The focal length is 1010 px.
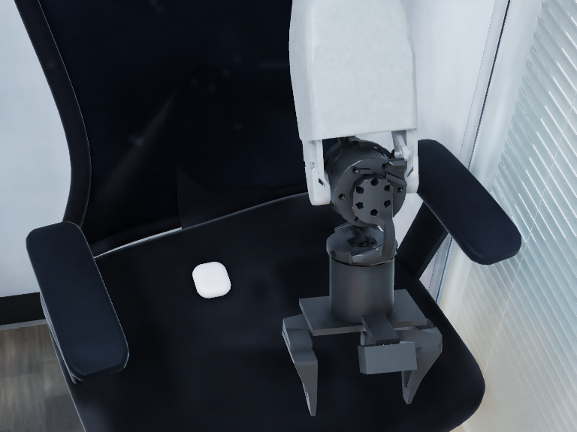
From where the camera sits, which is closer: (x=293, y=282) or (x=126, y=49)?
(x=126, y=49)

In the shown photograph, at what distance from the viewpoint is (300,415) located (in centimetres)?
137.7

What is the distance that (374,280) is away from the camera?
866 mm

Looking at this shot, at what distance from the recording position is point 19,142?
1.689m

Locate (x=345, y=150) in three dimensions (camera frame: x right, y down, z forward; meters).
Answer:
(0.049, -0.056, 0.861)

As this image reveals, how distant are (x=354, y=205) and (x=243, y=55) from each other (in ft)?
2.310

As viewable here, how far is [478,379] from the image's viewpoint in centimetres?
144.8

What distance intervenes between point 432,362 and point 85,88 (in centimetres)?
70.2

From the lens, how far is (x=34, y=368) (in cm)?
193.8

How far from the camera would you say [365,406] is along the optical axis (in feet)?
4.572

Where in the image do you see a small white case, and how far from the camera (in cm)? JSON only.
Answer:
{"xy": [208, 280], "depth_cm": 151.2}

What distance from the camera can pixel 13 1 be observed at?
149.9 centimetres

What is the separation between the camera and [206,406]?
137.8 centimetres

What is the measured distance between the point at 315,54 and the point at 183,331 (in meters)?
0.749

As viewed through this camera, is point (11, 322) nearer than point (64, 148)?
No

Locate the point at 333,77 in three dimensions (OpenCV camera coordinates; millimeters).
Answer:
(36, -111, 807)

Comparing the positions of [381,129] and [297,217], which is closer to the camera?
[381,129]

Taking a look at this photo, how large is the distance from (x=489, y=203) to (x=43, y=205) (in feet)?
2.718
